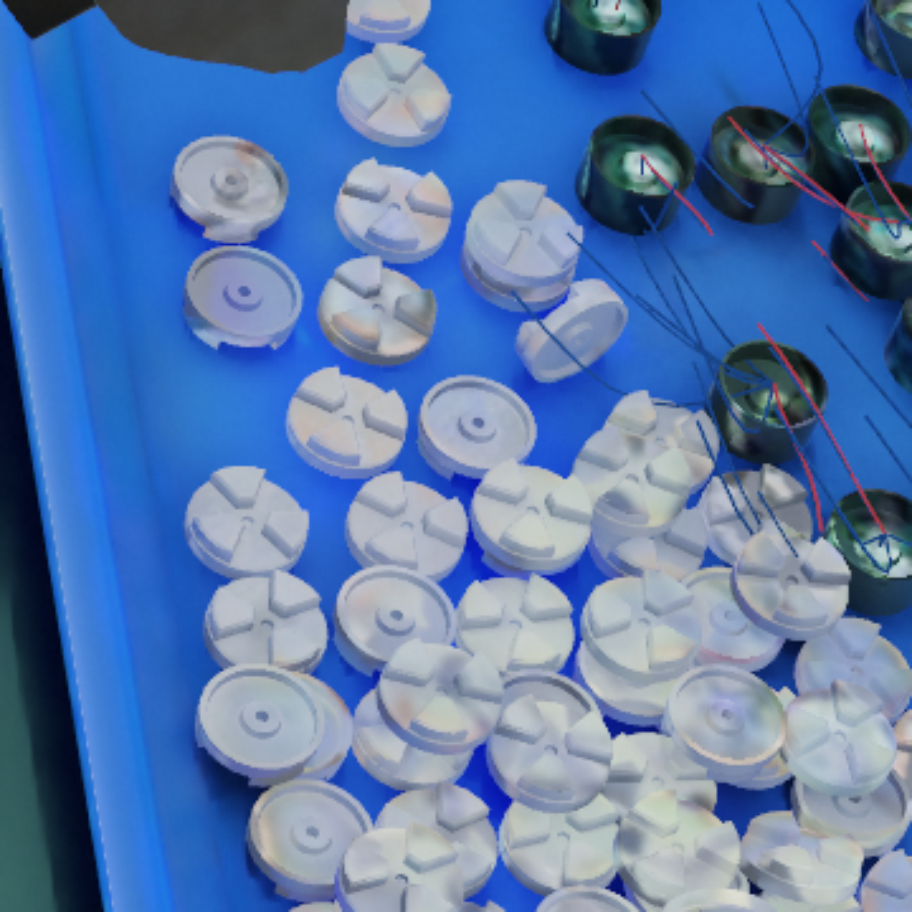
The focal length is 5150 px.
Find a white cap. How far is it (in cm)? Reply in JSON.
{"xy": [654, 847], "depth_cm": 81.7}
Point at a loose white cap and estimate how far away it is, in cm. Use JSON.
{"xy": [492, 416], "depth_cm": 87.0}
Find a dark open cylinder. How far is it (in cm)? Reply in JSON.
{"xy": [751, 363], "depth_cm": 89.1}
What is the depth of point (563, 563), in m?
0.851
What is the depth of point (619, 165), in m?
0.911
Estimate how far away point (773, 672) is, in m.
0.859
